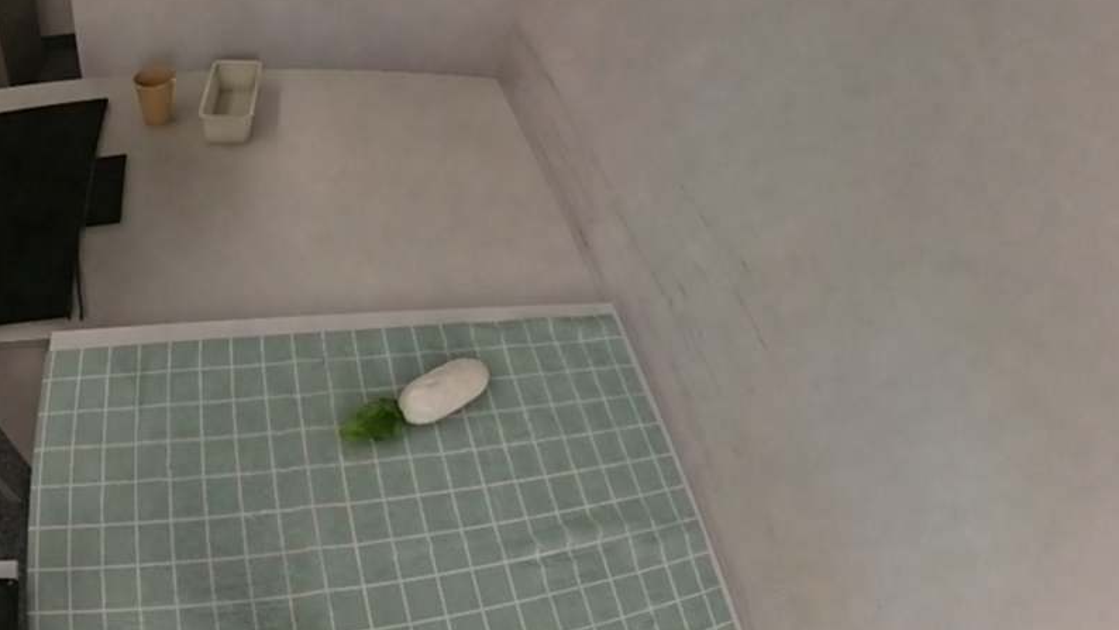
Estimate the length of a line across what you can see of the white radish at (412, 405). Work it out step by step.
Physical size ≈ 18.9 cm
Endpoints: (346, 439), (487, 368)
Size in pixels = √((487 - 346)² + (439 - 368)²) = 158 px
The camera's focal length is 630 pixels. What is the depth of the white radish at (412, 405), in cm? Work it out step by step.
Depth = focal length × physical size / size in pixels = 630 × 18.9 / 158 = 75.4 cm
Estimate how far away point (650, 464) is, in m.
0.786
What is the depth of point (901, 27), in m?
0.423
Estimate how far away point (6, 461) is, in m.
1.249
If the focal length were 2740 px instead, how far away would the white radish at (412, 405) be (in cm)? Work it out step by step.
Depth = focal length × physical size / size in pixels = 2740 × 18.9 / 158 = 327.8 cm
